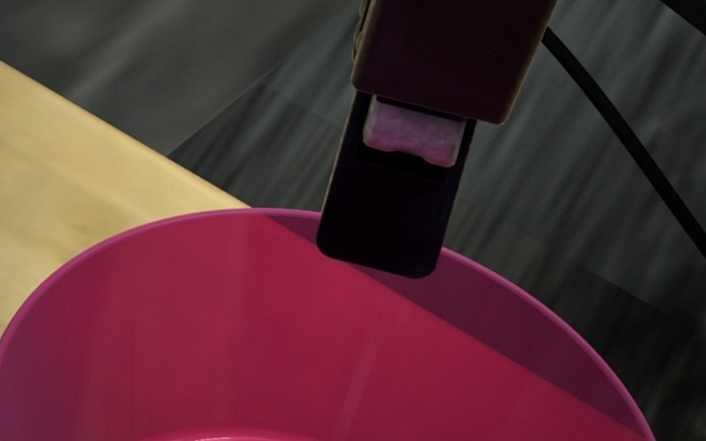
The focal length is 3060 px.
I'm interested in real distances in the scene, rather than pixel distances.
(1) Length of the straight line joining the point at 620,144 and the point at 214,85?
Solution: 0.32 m
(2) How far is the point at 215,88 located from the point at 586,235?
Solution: 0.31 m
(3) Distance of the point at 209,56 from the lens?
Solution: 2.38 m
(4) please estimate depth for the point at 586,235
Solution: 2.31 m
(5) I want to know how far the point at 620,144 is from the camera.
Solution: 2.40 m
